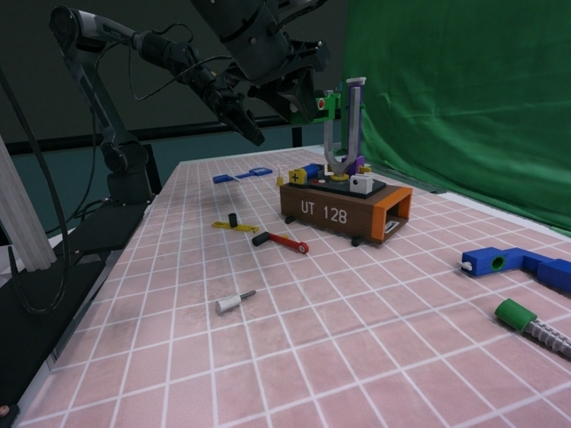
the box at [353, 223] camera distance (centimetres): 42.8
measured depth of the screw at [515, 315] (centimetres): 26.3
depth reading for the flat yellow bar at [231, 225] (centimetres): 49.6
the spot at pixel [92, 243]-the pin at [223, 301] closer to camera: pin at [223, 301]
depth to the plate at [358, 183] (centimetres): 41.9
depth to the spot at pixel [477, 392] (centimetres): 21.7
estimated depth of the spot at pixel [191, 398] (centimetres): 21.0
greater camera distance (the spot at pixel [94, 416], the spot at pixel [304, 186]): spot at pixel [304, 186]
